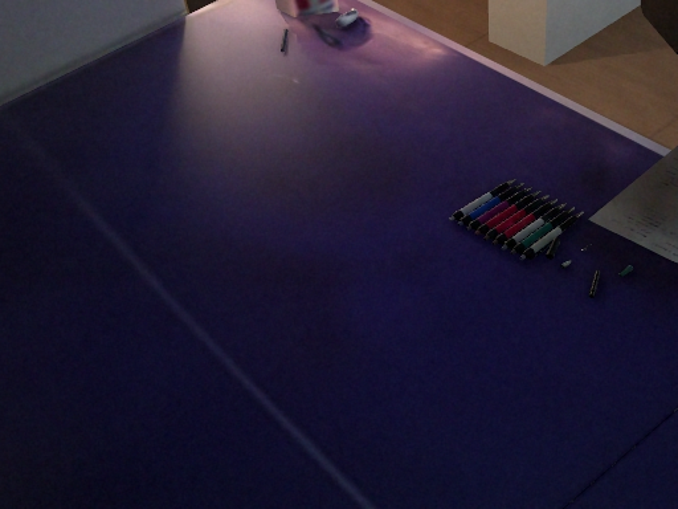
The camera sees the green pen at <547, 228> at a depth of 1.33 m.
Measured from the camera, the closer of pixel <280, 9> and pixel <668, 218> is pixel <668, 218>.
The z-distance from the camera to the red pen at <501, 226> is 1.34 m.
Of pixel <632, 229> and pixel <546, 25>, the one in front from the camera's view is pixel <632, 229>.
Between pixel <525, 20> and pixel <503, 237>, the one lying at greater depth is pixel <525, 20>.
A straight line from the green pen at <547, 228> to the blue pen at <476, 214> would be 0.11 m long.
